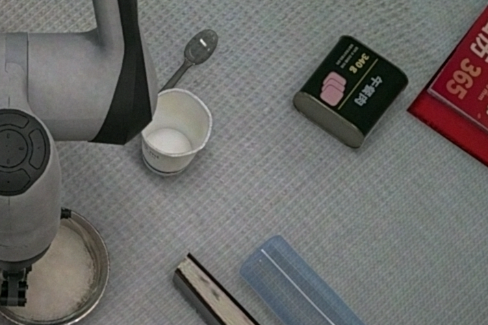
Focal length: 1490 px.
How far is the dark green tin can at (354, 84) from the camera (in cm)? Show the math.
Actual size ≈ 10.1 cm
Endpoints: (321, 128), (379, 53)
Size in the image = √((379 - 321)² + (128 - 53)²) = 95 px
Distance = focal length · actual size / size in the image = 1490 · 10.1 / 95 = 158.4 cm
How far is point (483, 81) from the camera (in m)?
1.64
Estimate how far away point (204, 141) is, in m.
1.54
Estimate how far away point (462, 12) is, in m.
1.68
